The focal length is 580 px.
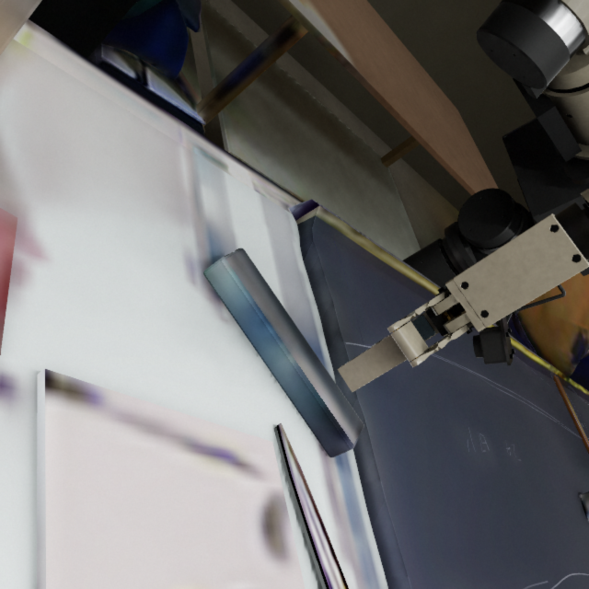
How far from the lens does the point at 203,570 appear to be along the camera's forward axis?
35.0 centimetres

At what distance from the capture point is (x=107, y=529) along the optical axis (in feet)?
1.033

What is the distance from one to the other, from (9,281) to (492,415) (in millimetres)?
731

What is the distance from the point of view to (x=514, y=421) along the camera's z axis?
94.4cm

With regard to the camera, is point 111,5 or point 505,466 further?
point 111,5

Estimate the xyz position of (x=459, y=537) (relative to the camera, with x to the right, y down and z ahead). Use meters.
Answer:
(0.172, 0.252, 0.600)

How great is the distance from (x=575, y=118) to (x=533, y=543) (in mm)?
569

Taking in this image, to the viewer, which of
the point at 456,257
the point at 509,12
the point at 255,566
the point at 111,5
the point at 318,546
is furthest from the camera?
the point at 111,5

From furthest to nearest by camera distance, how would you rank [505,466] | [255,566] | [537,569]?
1. [505,466]
2. [537,569]
3. [255,566]

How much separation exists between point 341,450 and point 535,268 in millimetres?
240

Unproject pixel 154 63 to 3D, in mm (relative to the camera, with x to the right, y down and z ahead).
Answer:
(-373, -612, 1534)

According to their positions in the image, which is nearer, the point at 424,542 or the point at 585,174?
the point at 424,542

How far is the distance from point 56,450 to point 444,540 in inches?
16.21

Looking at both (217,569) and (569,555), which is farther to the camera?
(569,555)

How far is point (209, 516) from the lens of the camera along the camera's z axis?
37.3 centimetres

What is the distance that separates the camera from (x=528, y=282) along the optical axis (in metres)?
0.374

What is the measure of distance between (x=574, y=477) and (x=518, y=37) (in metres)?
0.788

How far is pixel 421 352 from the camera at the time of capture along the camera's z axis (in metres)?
0.387

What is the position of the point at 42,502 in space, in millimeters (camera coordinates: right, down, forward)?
(-130, 107, 298)

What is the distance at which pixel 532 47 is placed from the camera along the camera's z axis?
0.651 meters

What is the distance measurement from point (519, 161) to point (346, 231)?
407 millimetres

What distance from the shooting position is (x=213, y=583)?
35.1 cm

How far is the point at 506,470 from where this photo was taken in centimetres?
80.2
